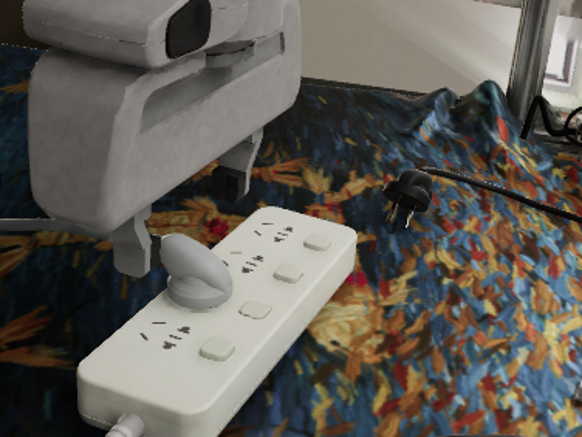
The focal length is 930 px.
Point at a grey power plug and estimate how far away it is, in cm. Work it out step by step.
Position in the image: (201, 268)
Edge pixels: (196, 240), (196, 307)
Apparent size = 307 - 240 = 67 px
Actual size: about 3.7 cm
Distance = focal length * actual size / apparent size = 930 * 3.7 / 67 = 51.4 cm
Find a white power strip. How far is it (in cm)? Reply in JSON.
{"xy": [158, 371], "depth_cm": 45.8}
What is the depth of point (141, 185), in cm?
41.7
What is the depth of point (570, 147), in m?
0.871
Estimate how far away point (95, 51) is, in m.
0.380
